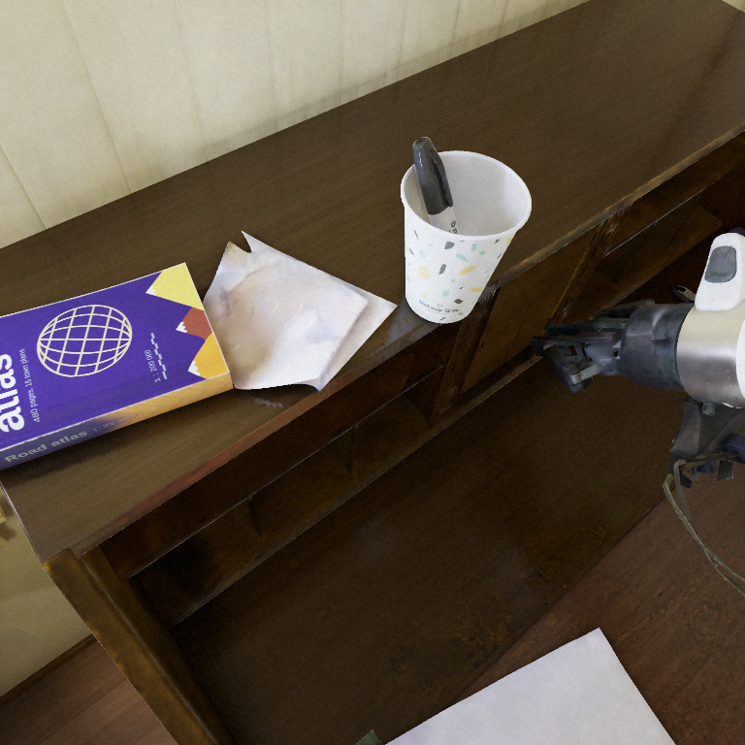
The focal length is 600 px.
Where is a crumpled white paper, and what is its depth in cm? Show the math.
Pixel: (297, 303)
Edges: (206, 293), (347, 361)
Apparent size = √((347 - 206)² + (361 - 293)²) = 157 px
Real size ≈ 12.6 cm
Distance from the camera = focal length · real size / apparent size = 600 · 12.6 / 157 = 48.2 cm
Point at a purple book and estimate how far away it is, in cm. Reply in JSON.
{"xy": [137, 365], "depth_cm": 41.7}
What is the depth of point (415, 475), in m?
0.69
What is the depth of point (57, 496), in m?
0.40
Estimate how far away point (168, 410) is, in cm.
43.3
